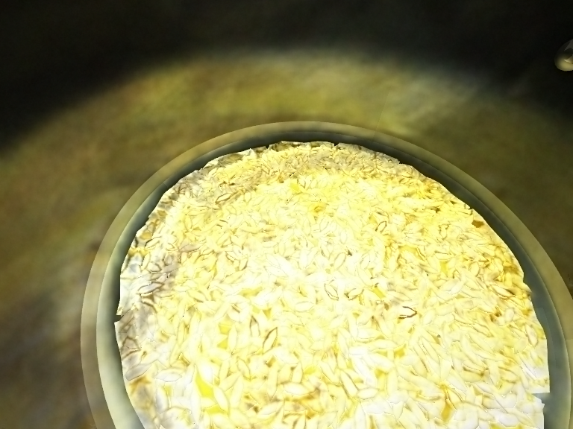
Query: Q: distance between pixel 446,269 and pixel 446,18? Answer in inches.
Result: 3.8
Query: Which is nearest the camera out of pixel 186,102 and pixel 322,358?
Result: pixel 322,358
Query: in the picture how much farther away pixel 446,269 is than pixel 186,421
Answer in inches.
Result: 1.3
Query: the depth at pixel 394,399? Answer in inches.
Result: 2.8
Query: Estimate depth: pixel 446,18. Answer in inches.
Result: 3.9
